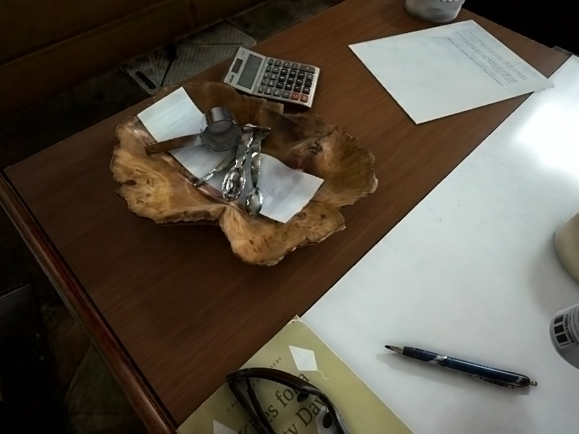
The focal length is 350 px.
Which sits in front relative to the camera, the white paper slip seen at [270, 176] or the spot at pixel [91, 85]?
white paper slip seen at [270, 176]
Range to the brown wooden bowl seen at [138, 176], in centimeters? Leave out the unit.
39
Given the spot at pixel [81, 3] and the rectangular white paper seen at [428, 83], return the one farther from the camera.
spot at pixel [81, 3]
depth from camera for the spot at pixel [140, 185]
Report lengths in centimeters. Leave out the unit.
38
